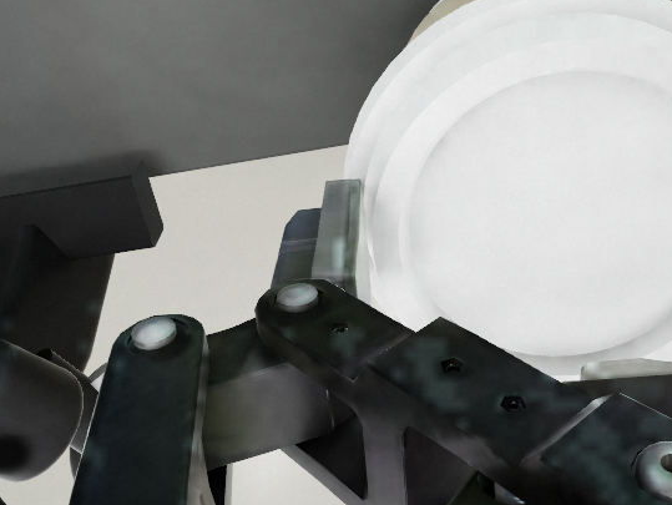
Point (451,105) lies at roughly 0.15 m from the camera.
The real-world distance between point (451,119) and point (62,316) is approximately 0.14 m.
From where the picture was taken, point (380,337) is about 0.11 m away.
Seen from the camera, point (62,316) lies at a depth of 0.25 m.
Point (211,418) sits 0.11 m from the camera.
The vector from point (283,248) to point (380,337) has a length of 0.04 m.
